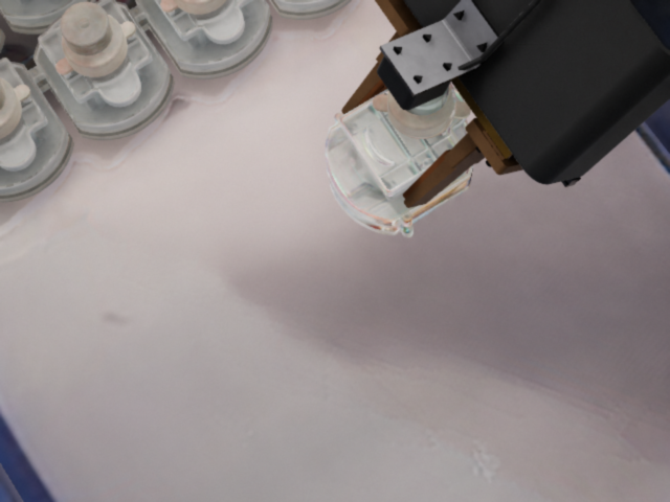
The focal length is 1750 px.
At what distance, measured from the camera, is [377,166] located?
81.7 centimetres

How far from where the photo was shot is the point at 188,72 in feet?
3.053

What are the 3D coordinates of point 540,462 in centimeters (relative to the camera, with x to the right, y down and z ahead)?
(10.2, 10.5, 87.0)

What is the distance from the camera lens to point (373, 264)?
35.68 inches

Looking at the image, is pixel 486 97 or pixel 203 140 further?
pixel 203 140

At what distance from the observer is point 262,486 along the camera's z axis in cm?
87.3

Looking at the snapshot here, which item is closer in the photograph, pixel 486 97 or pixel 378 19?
pixel 486 97

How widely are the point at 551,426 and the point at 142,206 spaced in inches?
9.50

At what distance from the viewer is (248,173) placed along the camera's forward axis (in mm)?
925

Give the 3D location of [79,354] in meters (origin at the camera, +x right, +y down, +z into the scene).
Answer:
(-0.131, 0.053, 0.899)

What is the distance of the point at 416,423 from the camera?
2.885 ft

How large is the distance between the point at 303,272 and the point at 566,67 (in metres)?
0.226

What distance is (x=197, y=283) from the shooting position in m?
0.907

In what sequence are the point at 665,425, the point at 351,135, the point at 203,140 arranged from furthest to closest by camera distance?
the point at 203,140, the point at 665,425, the point at 351,135

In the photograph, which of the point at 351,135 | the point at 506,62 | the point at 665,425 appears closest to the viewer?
the point at 506,62

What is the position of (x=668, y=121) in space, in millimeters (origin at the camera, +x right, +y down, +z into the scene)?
(172, -67, 905)

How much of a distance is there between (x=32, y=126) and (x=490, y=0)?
26.0 centimetres

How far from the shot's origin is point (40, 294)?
91.0 centimetres

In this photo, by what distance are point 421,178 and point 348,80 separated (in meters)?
0.143

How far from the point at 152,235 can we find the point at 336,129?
5.08 inches

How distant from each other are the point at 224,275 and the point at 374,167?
0.425 ft

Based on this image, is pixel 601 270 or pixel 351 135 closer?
pixel 351 135

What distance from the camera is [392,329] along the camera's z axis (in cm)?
89.5
